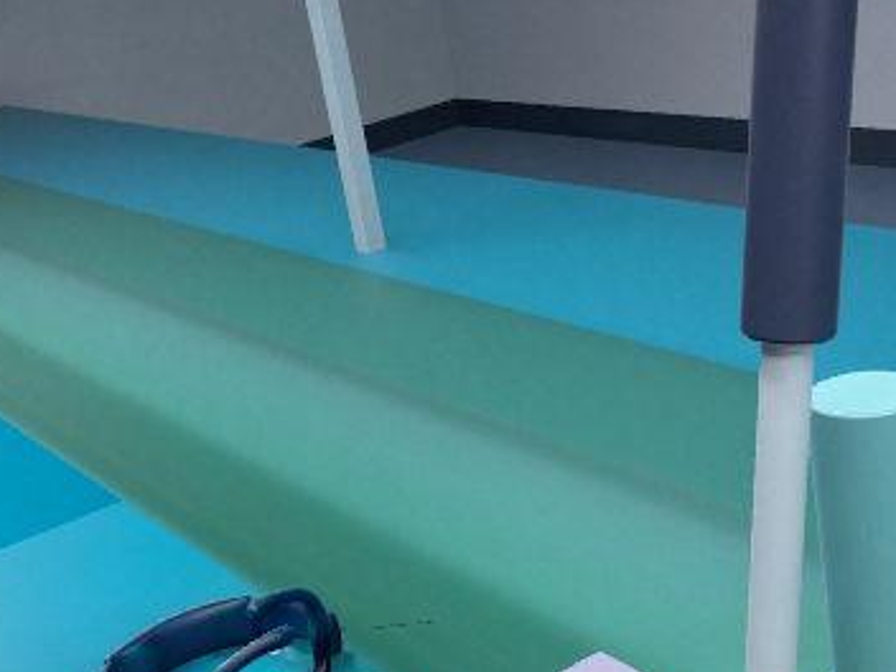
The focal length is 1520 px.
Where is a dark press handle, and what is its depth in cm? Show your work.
Position in the image: (795, 133)
Edge pixels: (745, 335), (829, 339)
Span in pixels = sqrt((829 - 745)^2 + (339 - 335)^2) = 84 px
True span: about 1.8 cm
Depth = focal length * true span / span in pixels = 1520 * 1.8 / 84 = 32.6 cm
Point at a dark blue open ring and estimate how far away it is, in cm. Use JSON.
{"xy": [268, 622], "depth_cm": 103.2}
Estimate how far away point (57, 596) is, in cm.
117.2
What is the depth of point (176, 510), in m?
1.297
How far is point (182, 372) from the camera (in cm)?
165.2
